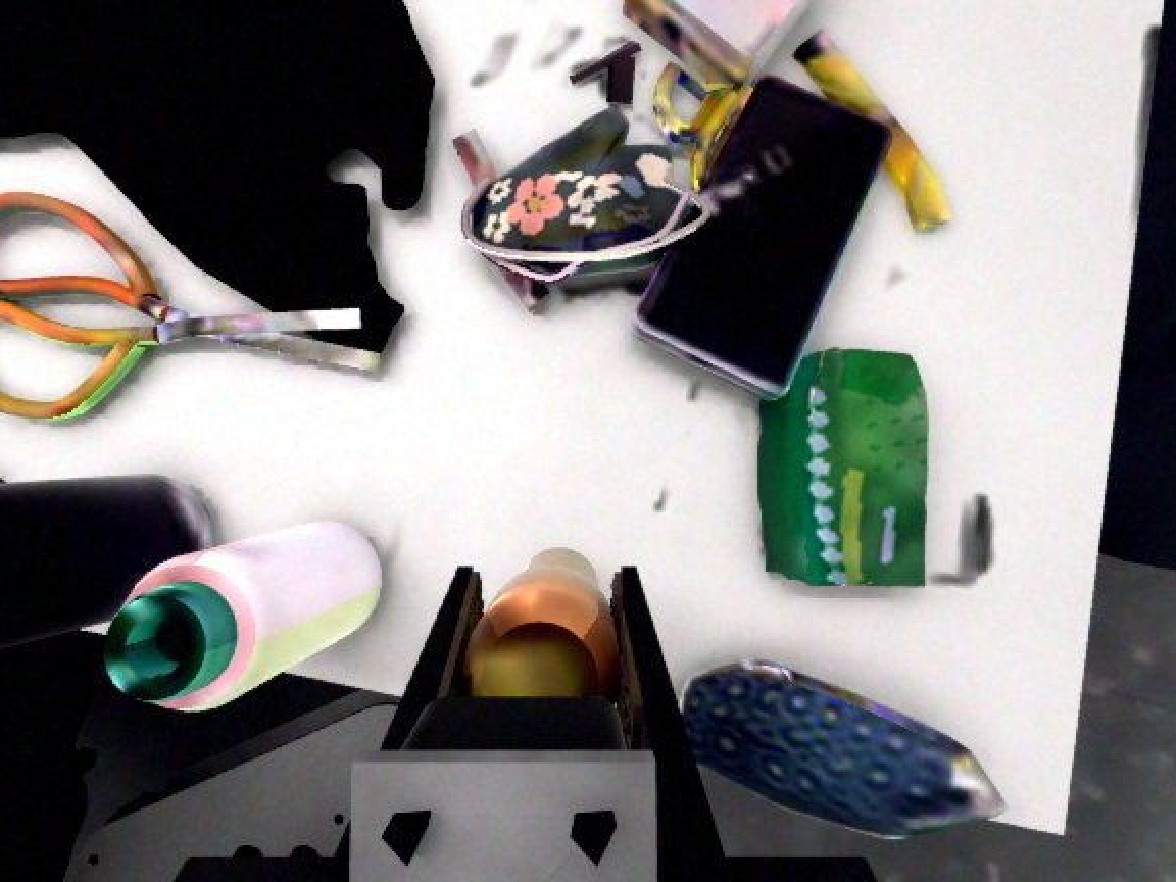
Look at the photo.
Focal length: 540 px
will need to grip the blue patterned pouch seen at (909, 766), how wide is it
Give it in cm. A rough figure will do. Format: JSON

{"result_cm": 5}

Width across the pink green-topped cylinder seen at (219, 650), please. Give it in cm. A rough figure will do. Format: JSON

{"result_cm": 5}

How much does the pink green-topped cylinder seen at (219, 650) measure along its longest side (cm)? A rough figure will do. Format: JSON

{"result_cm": 11}

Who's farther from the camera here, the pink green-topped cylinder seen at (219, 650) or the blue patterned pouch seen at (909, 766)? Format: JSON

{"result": "blue patterned pouch"}

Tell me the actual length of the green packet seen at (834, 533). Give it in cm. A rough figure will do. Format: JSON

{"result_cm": 11}

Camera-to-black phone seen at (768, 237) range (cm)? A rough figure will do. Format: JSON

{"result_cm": 26}

